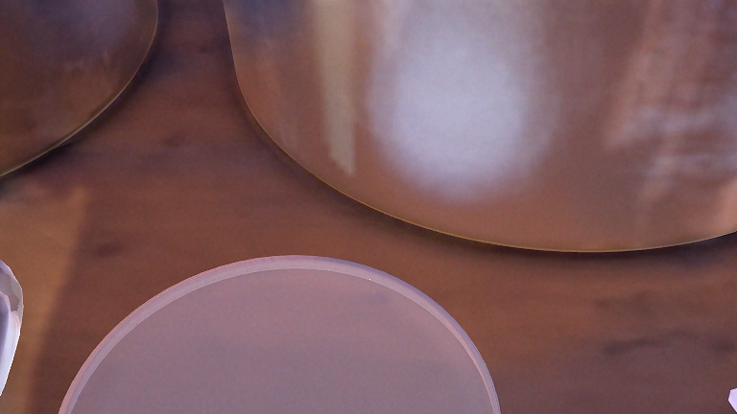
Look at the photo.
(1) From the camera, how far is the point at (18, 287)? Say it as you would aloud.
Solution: two hundred forty-nine millimetres
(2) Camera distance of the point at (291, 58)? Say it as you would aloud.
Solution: three hundred nineteen millimetres
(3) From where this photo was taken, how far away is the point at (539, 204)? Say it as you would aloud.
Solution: three hundred three millimetres
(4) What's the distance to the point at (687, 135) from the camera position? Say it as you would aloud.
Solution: two hundred seventy-nine millimetres
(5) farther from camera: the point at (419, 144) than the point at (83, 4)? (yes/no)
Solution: no
